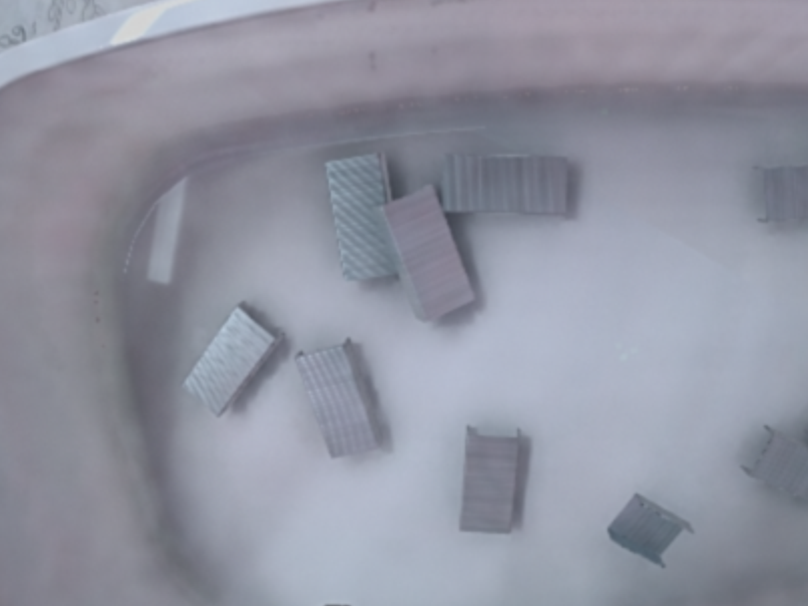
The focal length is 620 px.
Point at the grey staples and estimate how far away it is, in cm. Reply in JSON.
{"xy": [490, 496], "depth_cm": 14.4}
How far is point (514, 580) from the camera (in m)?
0.155
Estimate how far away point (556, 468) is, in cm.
14.9
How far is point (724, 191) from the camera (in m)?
0.135
